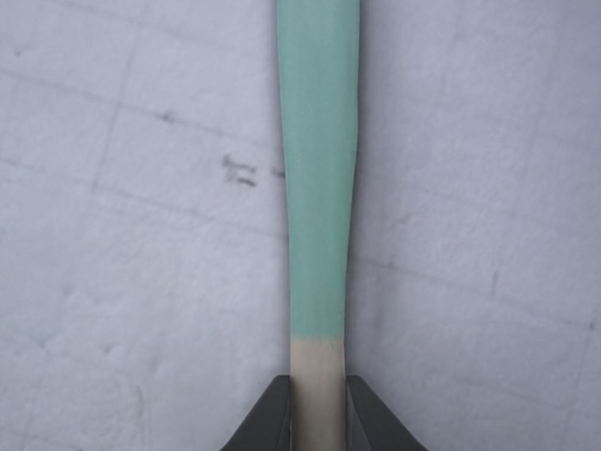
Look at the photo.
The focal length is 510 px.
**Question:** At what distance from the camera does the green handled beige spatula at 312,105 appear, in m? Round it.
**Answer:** about 0.11 meters

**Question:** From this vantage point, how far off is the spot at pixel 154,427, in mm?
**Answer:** about 119 millimeters

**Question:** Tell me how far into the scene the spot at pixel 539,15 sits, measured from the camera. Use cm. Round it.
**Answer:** about 12 centimeters

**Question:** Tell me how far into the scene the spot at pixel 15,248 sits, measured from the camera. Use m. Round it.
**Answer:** about 0.12 meters

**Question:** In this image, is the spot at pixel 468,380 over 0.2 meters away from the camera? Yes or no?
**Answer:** no

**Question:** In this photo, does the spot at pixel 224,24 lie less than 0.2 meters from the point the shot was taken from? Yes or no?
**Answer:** yes

